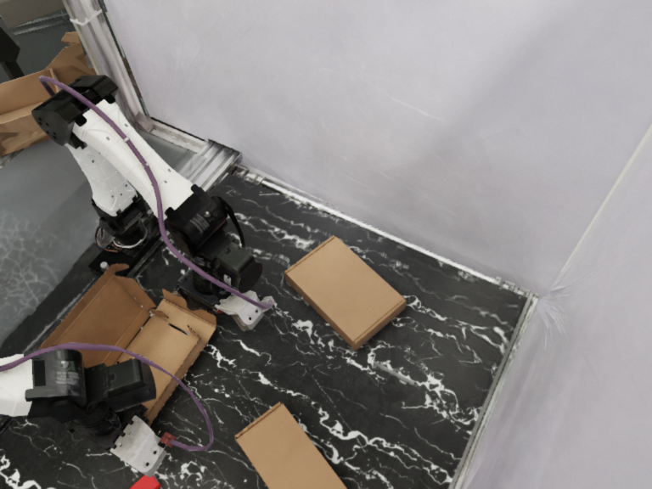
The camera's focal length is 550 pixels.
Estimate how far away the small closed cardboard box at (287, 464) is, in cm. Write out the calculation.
Actual size: about 9.4 cm
Edge pixels: (264, 482), (314, 444)
Size in pixels = sqrt((314 - 264)^2 + (482 - 444)^2) = 63 px
Distance from the camera = focal length * actual size / size in pixels = 550 * 9.4 / 63 = 82.1 cm
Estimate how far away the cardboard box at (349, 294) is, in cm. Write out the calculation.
Actual size: about 21.1 cm
Edge pixels: (309, 253), (382, 327)
Size in pixels = sqrt((382 - 309)^2 + (327 - 253)^2) = 104 px
Distance from the camera = focal length * actual size / size in pixels = 550 * 21.1 / 104 = 111.6 cm
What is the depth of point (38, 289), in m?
1.106
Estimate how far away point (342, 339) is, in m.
1.023
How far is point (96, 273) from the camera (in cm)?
112.2
